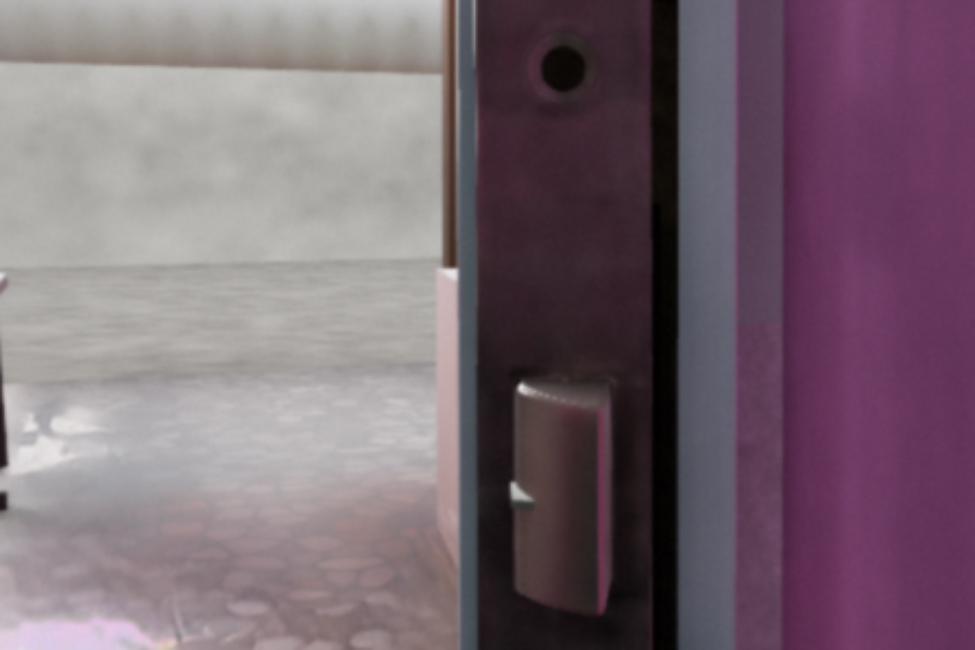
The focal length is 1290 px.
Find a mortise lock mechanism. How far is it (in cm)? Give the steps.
Location: (598, 328)
Edges: (475, 402), (652, 402)
Apparent size = 652 − 475 = 177 px
Actual size ≈ 2.1 cm
Depth = focal length × actual size ÷ apparent size = 1290 × 2.1 ÷ 177 = 15.3 cm
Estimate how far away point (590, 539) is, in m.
0.141
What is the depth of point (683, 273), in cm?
17.2
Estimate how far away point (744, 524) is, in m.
0.972
